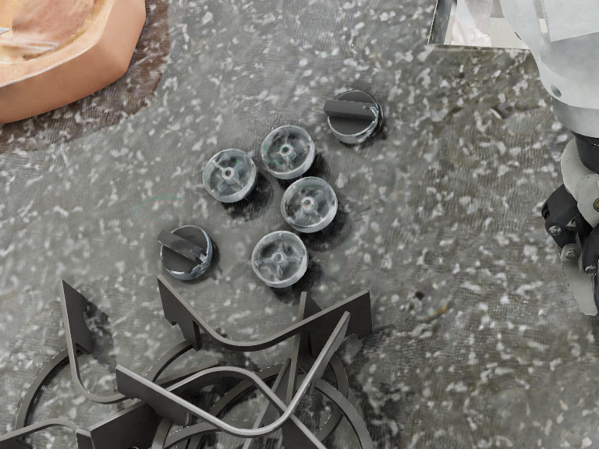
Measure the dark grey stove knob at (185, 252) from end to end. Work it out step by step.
True span ≈ 4.3 cm
Edges: (160, 257), (215, 247)
Apparent span = √((215 - 160)² + (257 - 247)²) = 56 px
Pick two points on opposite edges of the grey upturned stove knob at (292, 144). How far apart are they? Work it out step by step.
True span ≈ 4.3 cm
Edges: (272, 174), (304, 128)
Apparent span = √((304 - 272)² + (174 - 128)²) = 56 px
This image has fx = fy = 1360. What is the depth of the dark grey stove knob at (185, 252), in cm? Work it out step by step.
Depth = focal length · true span / apparent span = 1360 · 4.3 / 56 = 104.4 cm
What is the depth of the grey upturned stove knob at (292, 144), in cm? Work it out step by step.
Depth = focal length · true span / apparent span = 1360 · 4.3 / 56 = 104.4 cm
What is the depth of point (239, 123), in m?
1.088
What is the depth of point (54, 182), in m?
1.124
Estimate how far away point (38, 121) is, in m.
1.156
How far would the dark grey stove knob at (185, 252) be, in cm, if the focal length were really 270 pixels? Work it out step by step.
Depth = focal length · true span / apparent span = 270 · 4.3 / 56 = 20.7 cm
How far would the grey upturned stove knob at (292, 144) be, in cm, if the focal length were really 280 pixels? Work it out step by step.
Depth = focal length · true span / apparent span = 280 · 4.3 / 56 = 21.5 cm
